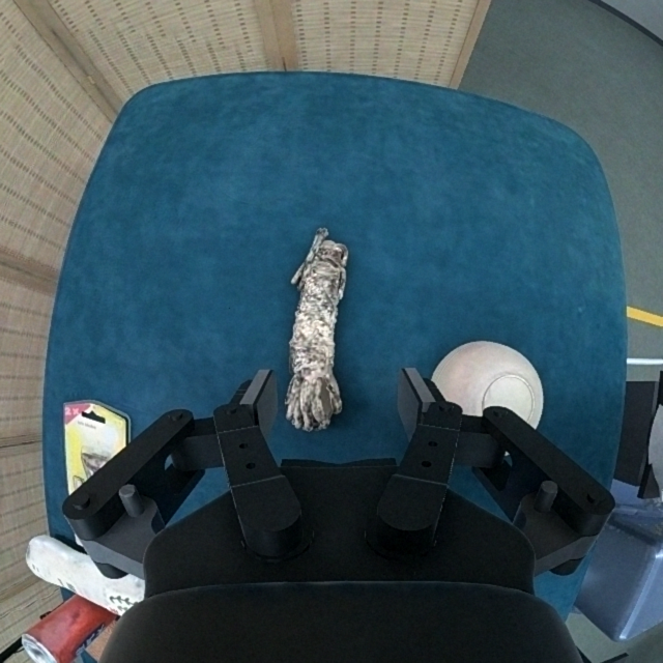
Would the spot at (379, 494) be more than 5 in from the camera in this shot? Answer yes or no.
Answer:
No.
How much further from the lens than the spot at (445, 521) is the spot at (635, 528)? Report lengths in inches.
Answer:
10.2
From the camera's point of view, is the spot at (36, 93) or the spot at (277, 162) farther away?
Answer:
spot at (36, 93)
Distance of the spot at (96, 582) from the lens? Report lengths in inches.
Answer:
8.9
Find the distance between the spot at (426, 268) and the camera. Report lengths in inches.
Answer:
12.3
